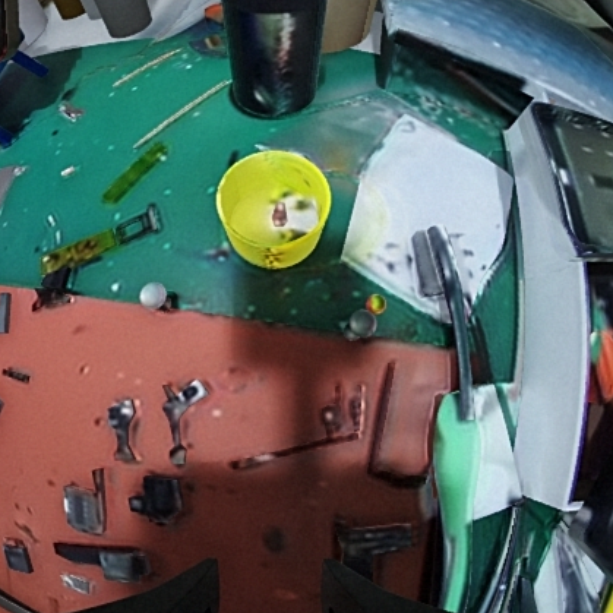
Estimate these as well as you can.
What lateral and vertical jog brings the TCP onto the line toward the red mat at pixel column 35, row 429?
Left 10.2 cm; up 2.6 cm

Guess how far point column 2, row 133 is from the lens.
Approx. 15.0 cm

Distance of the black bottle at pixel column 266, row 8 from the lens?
Approx. 9.4 cm

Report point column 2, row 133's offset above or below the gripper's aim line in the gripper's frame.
Up 18.5 cm

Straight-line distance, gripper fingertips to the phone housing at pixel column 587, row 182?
Approx. 18.6 cm

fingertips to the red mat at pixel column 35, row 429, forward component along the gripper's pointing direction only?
Approx. 4.5 cm

